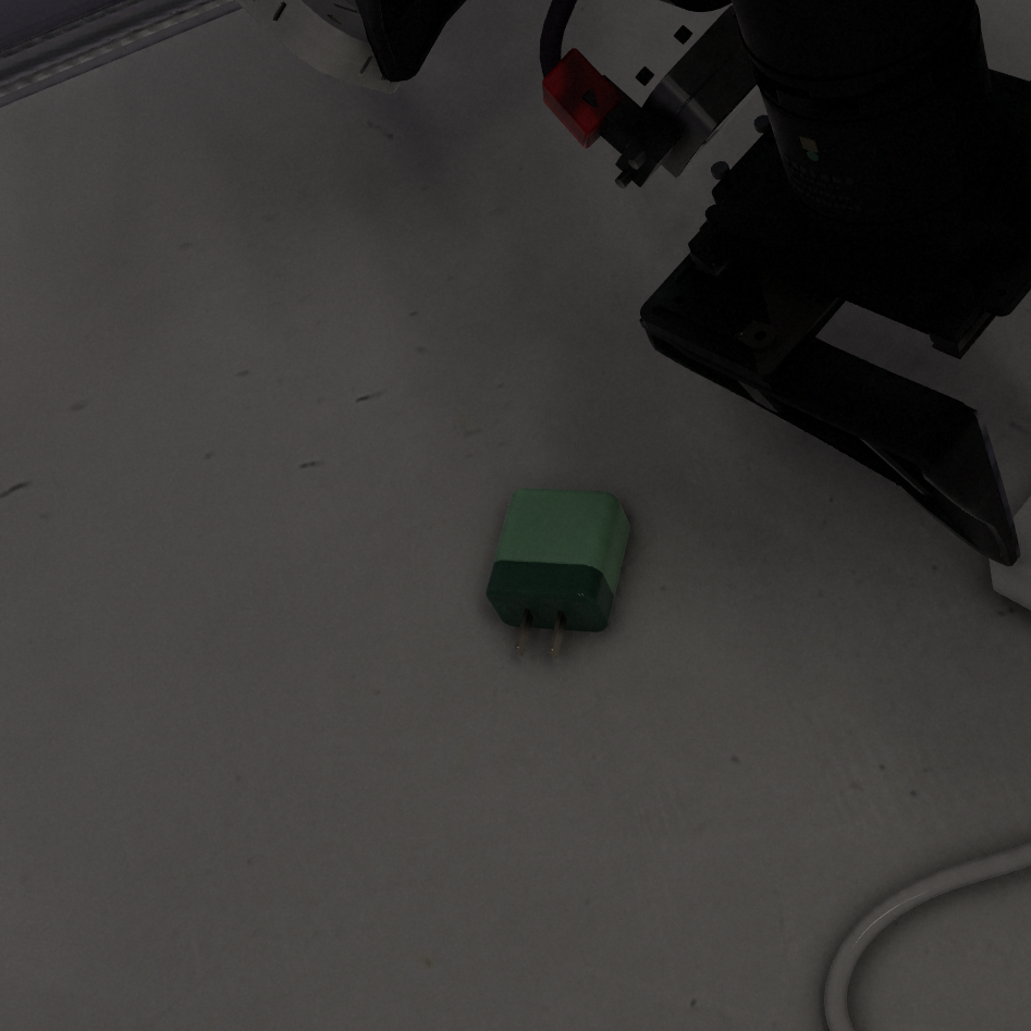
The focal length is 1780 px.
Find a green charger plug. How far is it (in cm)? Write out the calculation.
Location: (549, 590)
Endpoints: (494, 558), (617, 585)
Apparent size = √((617 − 494)² + (585 − 558)²) = 126 px
Actual size ≈ 4.5 cm
Depth = focal length × actual size / apparent size = 1780 × 4.5 / 126 = 63.6 cm
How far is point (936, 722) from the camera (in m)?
0.585
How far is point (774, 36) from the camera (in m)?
0.421
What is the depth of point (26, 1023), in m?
0.608
